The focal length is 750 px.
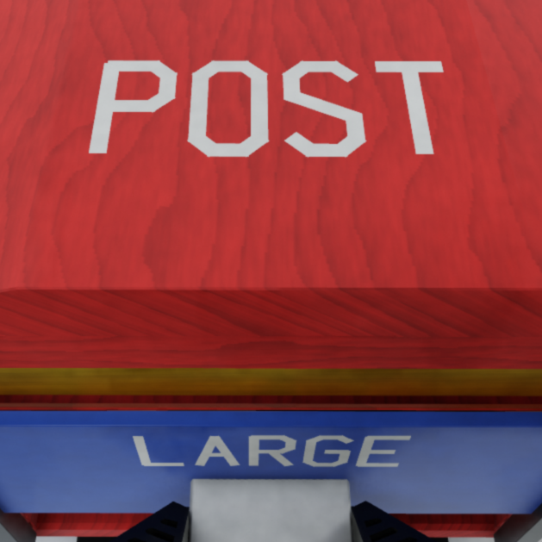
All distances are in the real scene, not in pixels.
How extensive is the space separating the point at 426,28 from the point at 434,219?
49mm

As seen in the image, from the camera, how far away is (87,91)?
137 mm

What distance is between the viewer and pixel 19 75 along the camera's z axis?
14.3 cm

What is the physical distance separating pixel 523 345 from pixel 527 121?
41mm

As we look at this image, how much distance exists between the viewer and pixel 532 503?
7.29 inches

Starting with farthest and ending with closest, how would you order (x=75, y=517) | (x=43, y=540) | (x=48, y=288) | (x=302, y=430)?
(x=43, y=540) > (x=75, y=517) > (x=302, y=430) > (x=48, y=288)

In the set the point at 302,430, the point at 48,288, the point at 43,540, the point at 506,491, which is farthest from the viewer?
the point at 43,540

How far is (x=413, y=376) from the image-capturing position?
147 millimetres

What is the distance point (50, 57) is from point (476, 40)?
0.274 feet

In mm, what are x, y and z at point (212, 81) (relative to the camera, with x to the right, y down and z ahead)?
(-11, -36, 139)

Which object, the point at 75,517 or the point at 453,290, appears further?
the point at 75,517

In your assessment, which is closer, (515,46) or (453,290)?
(453,290)

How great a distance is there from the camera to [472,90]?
13.9 centimetres

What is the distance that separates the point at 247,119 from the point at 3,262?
0.05 metres

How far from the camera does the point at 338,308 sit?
0.12m

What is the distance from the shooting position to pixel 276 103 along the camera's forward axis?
0.14 metres

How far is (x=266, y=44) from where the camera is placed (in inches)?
5.75

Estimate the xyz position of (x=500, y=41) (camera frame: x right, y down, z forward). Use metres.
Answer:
(0.046, -0.046, 0.150)

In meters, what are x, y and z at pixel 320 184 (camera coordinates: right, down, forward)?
(0.008, -0.014, 0.125)

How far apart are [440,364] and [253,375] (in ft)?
0.12

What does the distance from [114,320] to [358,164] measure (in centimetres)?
4.9

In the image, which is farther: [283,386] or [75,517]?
[75,517]

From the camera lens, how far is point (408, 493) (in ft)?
0.58
